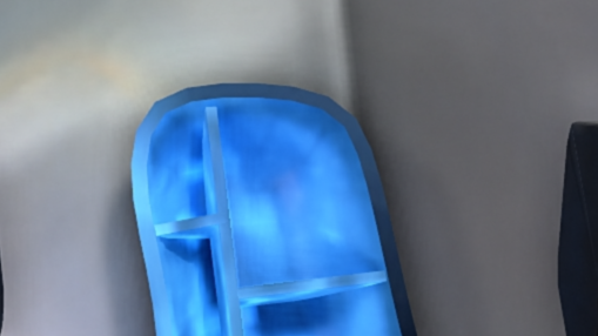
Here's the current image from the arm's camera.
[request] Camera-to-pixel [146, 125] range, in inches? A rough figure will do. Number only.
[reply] 5
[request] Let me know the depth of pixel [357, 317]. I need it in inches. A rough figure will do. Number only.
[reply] 5
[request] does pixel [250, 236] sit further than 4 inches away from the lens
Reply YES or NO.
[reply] YES
